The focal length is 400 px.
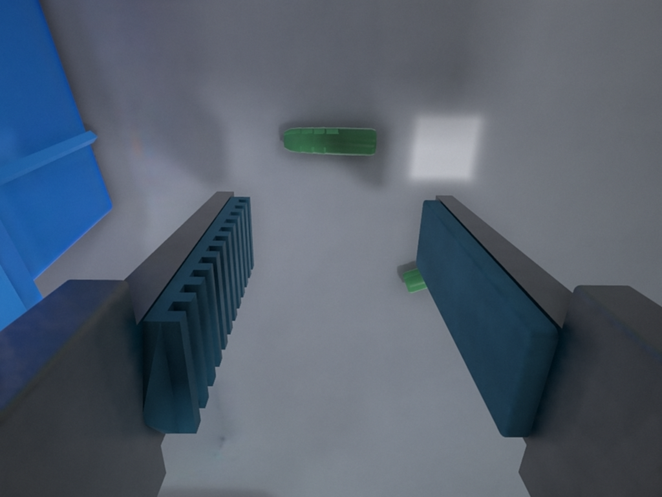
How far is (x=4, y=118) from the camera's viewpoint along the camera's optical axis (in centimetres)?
8.0

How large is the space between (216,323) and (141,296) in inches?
0.54

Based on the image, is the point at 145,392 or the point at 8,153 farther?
the point at 8,153

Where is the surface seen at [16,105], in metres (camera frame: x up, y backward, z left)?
(0.030, -0.084, 0.066)

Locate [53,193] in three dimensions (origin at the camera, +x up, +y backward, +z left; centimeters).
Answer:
(1.3, -9.3, 6.4)

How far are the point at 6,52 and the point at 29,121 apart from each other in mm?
13

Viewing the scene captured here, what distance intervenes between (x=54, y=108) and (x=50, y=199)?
0.074 ft

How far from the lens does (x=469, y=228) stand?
69mm

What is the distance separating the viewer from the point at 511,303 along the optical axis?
0.155 feet

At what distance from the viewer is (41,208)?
88 millimetres

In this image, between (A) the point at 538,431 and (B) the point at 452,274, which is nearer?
(A) the point at 538,431

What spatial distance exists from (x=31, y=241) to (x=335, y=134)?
7.2 centimetres

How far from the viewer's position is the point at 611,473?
35 mm

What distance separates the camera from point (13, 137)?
8.2 centimetres

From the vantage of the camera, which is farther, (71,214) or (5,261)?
(71,214)

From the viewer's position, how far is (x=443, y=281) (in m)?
0.07

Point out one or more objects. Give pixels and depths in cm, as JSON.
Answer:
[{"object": "green cylinder", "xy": [317, 140], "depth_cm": 10.3}]

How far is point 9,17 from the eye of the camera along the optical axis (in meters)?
0.08
